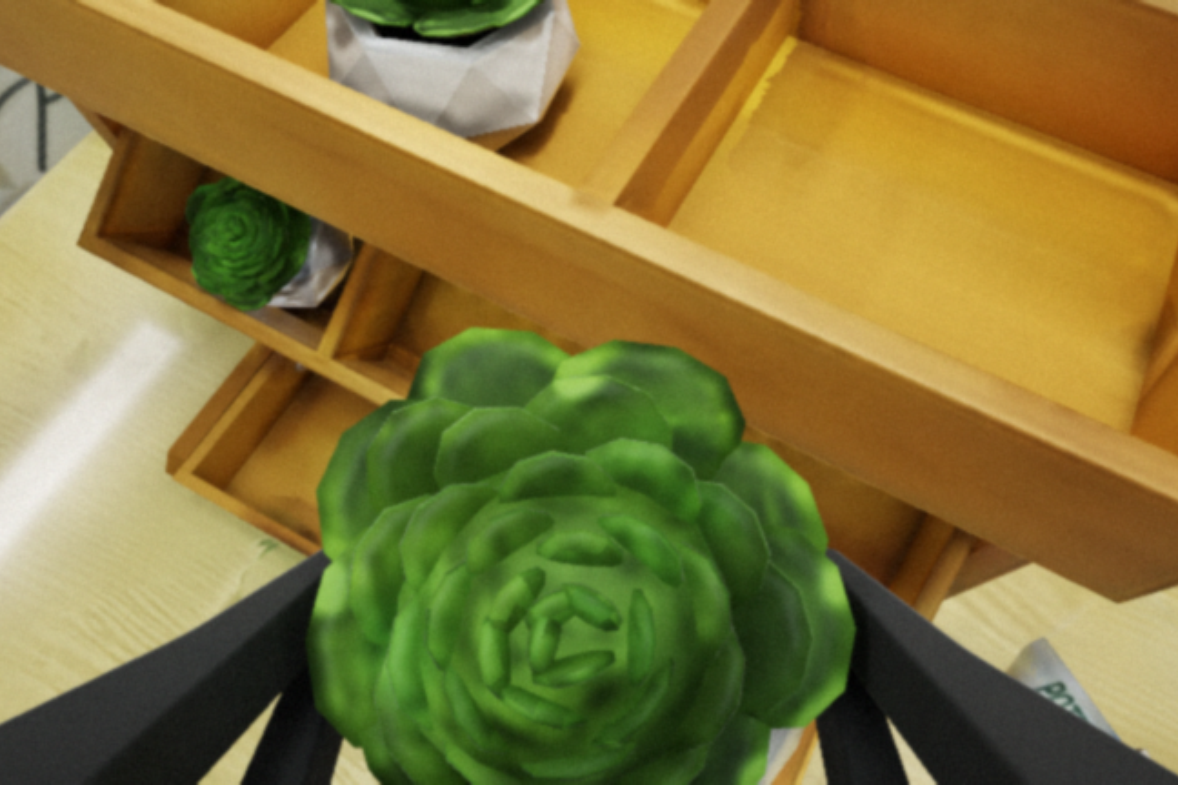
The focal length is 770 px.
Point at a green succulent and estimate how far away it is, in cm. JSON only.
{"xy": [626, 635], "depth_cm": 8.1}
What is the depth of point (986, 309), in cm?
19.8
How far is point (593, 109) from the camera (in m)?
0.222
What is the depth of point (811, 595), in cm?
9.2
